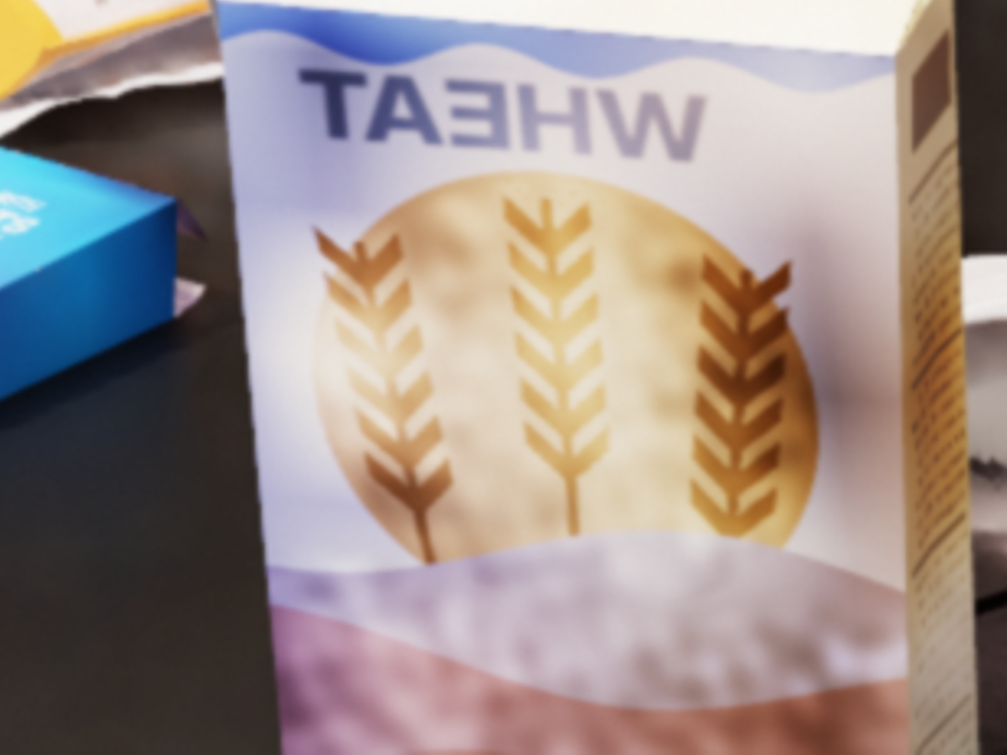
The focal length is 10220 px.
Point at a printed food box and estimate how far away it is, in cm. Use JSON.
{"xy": [701, 302], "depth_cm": 269.7}
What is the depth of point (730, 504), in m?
2.719
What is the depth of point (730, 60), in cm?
266.3
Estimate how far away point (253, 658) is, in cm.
300.2
